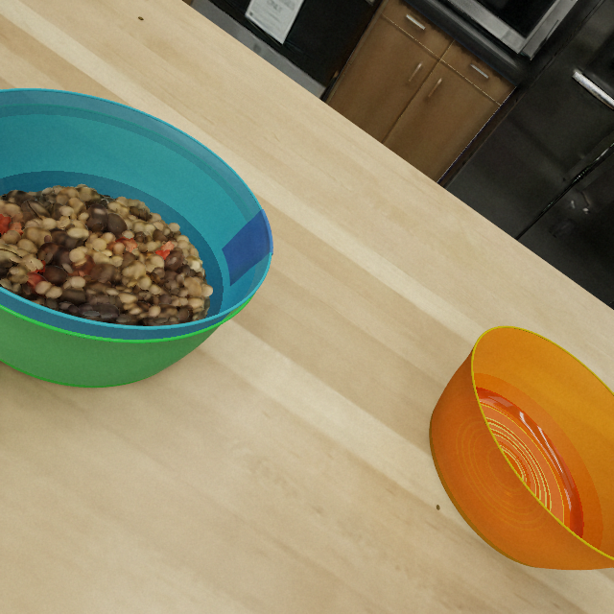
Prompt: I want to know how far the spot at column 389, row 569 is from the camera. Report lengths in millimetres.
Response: 198

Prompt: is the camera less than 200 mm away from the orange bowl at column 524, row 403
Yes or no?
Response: no

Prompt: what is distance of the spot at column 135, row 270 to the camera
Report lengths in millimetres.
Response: 191

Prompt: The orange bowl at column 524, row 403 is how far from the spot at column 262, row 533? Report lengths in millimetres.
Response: 186

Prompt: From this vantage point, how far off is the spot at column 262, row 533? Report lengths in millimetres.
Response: 183

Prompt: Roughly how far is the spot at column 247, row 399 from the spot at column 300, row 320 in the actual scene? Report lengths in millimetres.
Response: 63

